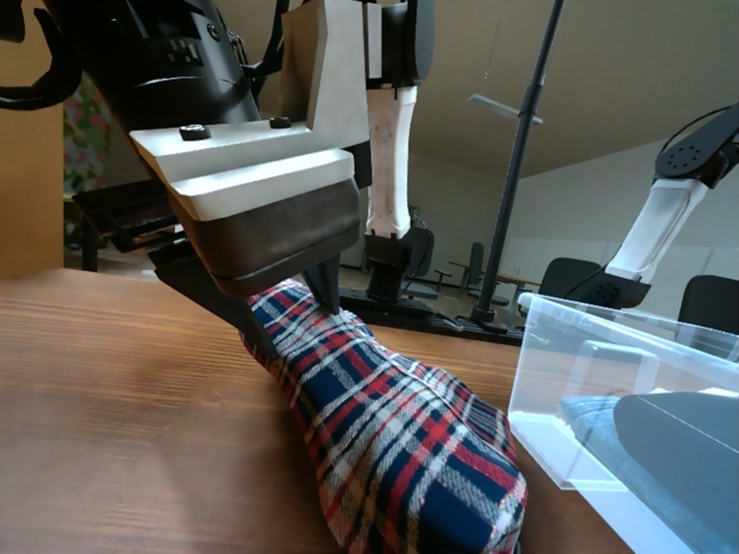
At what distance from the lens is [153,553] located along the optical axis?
0.355 ft

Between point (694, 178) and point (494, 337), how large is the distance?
44.0cm

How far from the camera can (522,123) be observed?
0.49 metres

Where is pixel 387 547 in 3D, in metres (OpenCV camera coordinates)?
(0.006, 0.096, 0.083)

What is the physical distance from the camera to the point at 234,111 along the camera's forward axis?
101 mm

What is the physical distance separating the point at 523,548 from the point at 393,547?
0.12m

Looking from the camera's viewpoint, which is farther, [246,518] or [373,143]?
[373,143]

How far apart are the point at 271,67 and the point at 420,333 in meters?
0.43

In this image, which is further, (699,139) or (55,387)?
(699,139)

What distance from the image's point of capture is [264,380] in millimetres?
236

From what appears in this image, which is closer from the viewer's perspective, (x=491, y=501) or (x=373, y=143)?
(x=491, y=501)

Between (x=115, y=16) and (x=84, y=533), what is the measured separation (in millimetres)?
215

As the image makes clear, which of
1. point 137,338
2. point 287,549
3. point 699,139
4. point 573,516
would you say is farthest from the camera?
point 699,139

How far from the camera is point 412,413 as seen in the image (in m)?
0.11

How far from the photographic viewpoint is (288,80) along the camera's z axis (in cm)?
6.3

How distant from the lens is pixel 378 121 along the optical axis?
290 millimetres

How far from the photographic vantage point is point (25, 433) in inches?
5.74

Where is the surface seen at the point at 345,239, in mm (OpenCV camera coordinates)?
(-7, -11, 66)

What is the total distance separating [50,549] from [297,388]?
0.12 meters

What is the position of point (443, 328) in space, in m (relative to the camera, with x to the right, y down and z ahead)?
(0.146, 0.102, 0.467)

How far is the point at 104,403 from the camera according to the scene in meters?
0.18

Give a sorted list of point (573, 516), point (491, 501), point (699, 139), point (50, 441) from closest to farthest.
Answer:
point (491, 501) → point (50, 441) → point (573, 516) → point (699, 139)

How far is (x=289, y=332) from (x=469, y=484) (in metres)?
0.12
